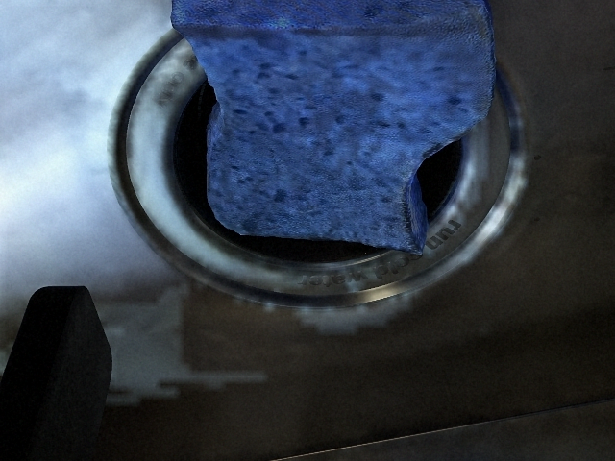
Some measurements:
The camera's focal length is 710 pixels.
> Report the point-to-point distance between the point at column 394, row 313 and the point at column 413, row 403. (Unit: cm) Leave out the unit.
4.6
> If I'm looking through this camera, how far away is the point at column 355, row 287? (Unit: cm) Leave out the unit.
25.6
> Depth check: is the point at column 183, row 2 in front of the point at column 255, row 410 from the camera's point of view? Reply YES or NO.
YES
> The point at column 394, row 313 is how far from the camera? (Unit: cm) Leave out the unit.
25.8
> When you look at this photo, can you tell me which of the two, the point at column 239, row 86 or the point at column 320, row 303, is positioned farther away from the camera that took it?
point at column 320, row 303
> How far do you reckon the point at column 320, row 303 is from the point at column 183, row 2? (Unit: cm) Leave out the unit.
13.8
